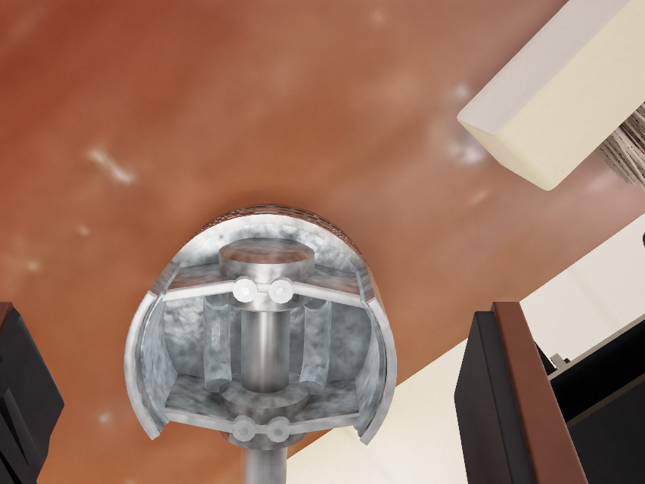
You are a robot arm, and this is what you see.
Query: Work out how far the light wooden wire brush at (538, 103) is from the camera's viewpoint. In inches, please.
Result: 4.8
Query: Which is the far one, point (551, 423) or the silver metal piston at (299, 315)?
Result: silver metal piston at (299, 315)
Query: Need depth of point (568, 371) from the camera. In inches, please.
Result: 30.3
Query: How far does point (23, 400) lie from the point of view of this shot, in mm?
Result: 112
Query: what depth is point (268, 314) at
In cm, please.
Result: 13.5
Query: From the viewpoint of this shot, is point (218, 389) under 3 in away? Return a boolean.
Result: False
